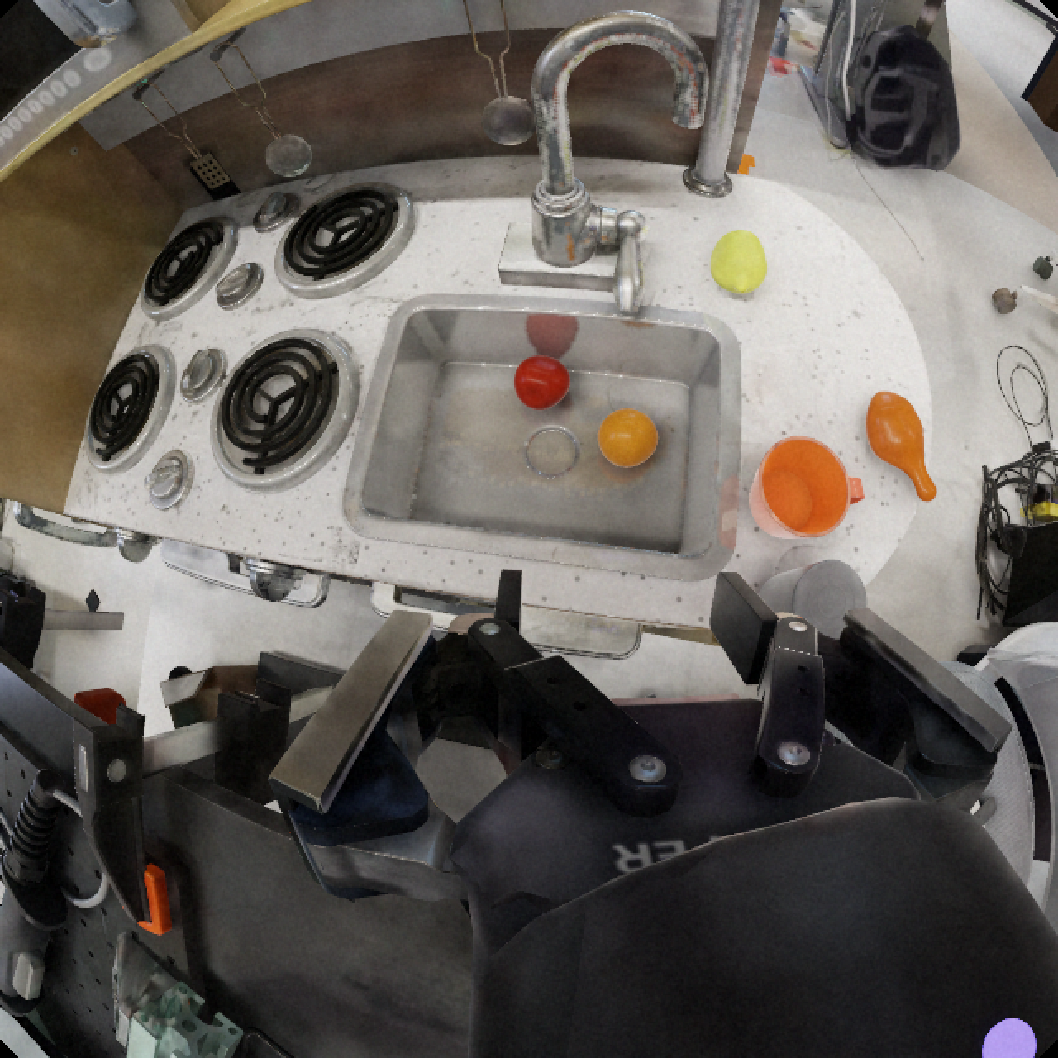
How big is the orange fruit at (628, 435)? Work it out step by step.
Real span ≈ 4.1 cm
Opposite edges: (606, 458), (648, 417)
Span in pixels = √((648 - 606)² + (458 - 417)²) = 59 px
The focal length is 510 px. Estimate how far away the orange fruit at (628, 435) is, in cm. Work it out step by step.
Depth = focal length × real span / span in pixels = 510 × 4.1 / 59 = 35.4 cm
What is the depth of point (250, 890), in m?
0.15
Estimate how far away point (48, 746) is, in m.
0.17
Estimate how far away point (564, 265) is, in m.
0.32
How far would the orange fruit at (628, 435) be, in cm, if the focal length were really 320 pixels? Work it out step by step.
Depth = focal length × real span / span in pixels = 320 × 4.1 / 59 = 22.2 cm
